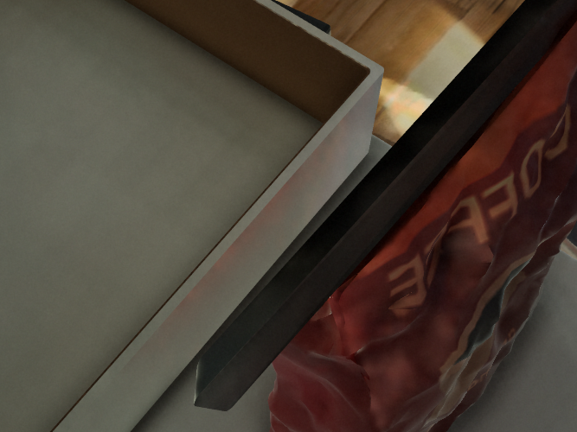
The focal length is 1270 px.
Question: Which is nearer to the camera, would you say: the spot at (50, 187) or the red bag at (360, 350)?
Answer: the red bag at (360, 350)

Question: i need the depth for the spot at (259, 214)
Round it.
Answer: 35 cm

Question: The spot at (510, 340): more than 50 cm from the lens or not? Answer yes or no.
Answer: no

Question: What's the z-distance of the spot at (563, 180) from the camera? Round it.
Answer: 29 cm

